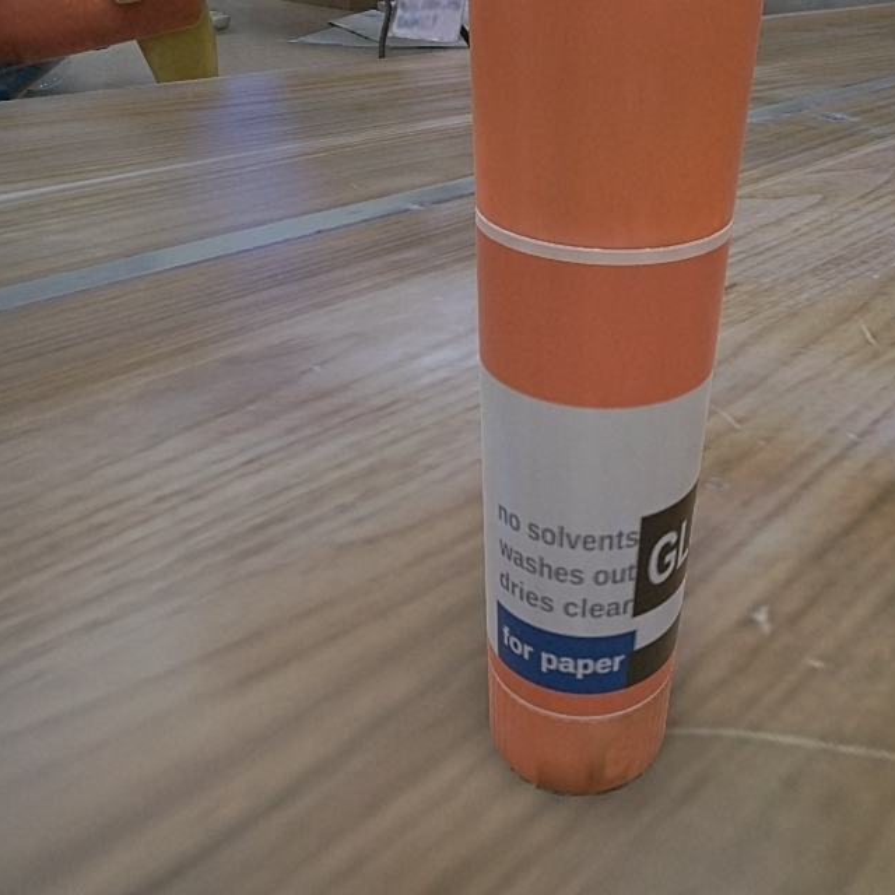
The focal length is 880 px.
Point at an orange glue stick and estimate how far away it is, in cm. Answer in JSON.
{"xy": [603, 460], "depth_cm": 9.0}
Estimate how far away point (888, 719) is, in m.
0.133
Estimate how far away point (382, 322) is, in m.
0.246
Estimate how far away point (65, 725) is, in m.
0.127
